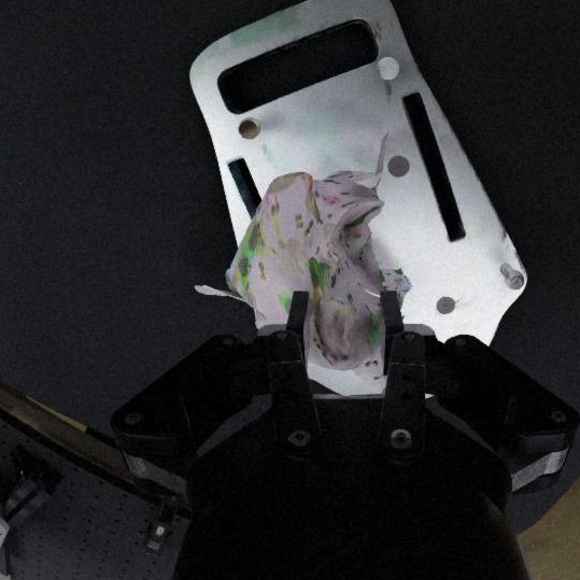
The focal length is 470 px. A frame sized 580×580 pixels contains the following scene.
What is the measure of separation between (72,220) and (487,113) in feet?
0.99

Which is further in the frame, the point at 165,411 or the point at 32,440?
the point at 32,440

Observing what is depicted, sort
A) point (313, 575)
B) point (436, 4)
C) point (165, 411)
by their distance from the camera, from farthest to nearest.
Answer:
point (436, 4), point (165, 411), point (313, 575)

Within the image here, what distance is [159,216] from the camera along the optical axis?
0.32 meters

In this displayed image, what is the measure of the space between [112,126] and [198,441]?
0.769 ft

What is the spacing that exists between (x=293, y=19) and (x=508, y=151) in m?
0.16

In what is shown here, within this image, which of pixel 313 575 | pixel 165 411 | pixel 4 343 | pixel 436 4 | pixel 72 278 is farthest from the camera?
pixel 4 343

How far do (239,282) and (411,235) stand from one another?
0.11 m

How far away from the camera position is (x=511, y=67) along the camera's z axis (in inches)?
9.74

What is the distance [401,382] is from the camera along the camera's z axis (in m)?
0.13

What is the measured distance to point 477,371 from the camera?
0.464 feet

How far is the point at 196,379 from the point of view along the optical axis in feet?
0.47

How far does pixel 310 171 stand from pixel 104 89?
0.15 meters

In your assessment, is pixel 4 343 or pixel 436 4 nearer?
pixel 436 4

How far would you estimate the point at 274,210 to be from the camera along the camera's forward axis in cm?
23.2

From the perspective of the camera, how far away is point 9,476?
18.63 inches

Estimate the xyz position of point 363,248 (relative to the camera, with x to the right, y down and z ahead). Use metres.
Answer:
(0.038, -0.022, 0.243)

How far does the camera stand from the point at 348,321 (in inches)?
7.30

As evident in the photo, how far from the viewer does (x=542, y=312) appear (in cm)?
31.6

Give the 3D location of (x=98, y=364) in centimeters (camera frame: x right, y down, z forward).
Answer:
(-16.5, 6.6, 37.9)

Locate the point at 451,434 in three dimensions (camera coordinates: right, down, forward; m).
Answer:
(0.042, 0.040, 0.117)
